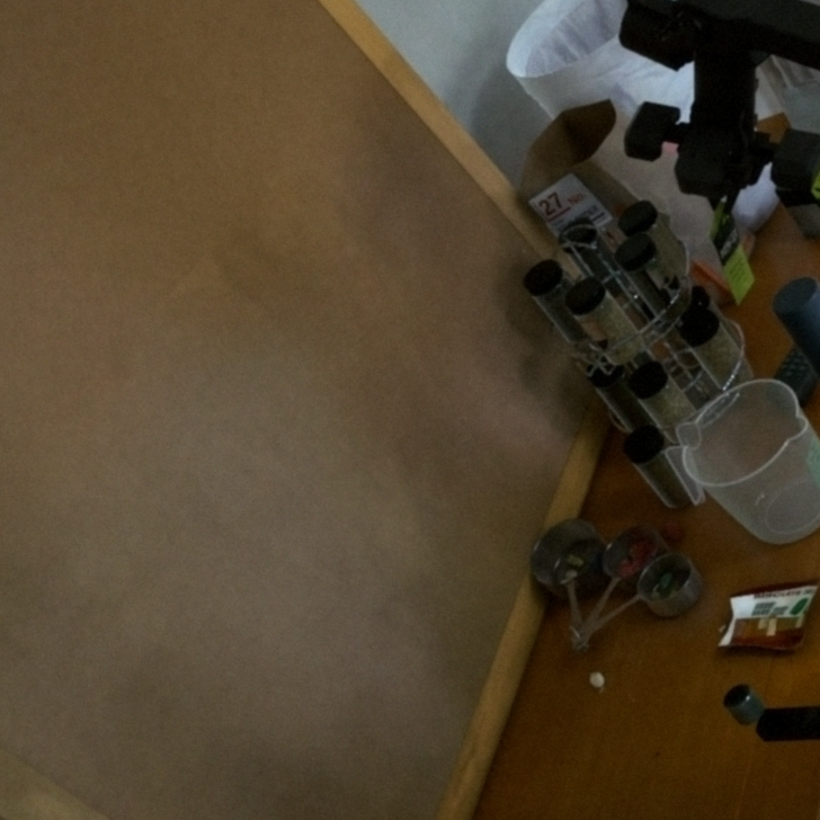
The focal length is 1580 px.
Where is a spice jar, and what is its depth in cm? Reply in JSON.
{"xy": [652, 279], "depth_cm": 162.7}
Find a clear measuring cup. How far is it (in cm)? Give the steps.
Position in the image: (766, 420)
Opposite edges: (714, 399), (798, 539)
Size in pixels = sqrt((798 - 714)^2 + (539 - 399)^2) = 163 px
True size ≈ 16.2 cm
Distance = focal length * true size / size in pixels = 1580 * 16.2 / 163 = 157.0 cm
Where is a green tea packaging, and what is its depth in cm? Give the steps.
Position in the image: (737, 281)
Opposite edges: (715, 208), (744, 296)
Size in pixels = sqrt((744 - 715)^2 + (296 - 208)^2) = 93 px
True size ≈ 9.5 cm
Distance = focal length * true size / size in pixels = 1580 * 9.5 / 93 = 161.4 cm
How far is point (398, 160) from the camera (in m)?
1.661
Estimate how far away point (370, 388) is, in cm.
156.4
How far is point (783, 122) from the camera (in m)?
2.092
